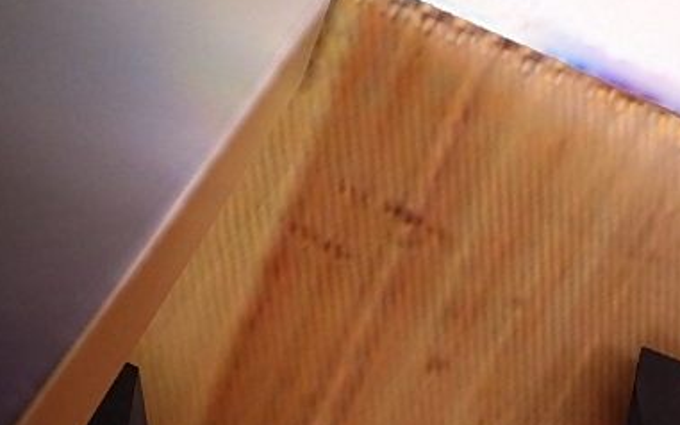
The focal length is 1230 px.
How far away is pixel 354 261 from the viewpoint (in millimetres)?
124

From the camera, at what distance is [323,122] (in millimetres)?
118

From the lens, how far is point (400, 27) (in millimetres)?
114

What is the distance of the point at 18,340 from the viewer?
45mm

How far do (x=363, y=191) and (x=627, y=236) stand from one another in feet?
0.088

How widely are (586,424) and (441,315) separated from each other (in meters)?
0.020

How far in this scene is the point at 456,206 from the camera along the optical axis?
0.121 m

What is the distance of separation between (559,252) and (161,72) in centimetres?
6.0

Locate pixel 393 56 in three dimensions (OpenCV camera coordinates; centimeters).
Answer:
(0.5, -1.5, 11.5)

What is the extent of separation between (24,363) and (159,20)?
0.041 m

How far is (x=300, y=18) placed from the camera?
9.4 centimetres

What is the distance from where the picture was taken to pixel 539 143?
0.117 metres

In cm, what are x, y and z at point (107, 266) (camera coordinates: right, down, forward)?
(-1.0, 0.2, 5.1)

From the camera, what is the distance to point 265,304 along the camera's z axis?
127 mm

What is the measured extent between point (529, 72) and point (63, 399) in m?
0.074

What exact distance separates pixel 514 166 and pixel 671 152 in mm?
15

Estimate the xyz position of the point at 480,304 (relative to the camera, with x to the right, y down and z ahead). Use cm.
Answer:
(1.4, 0.9, 12.5)

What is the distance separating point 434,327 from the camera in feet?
0.415
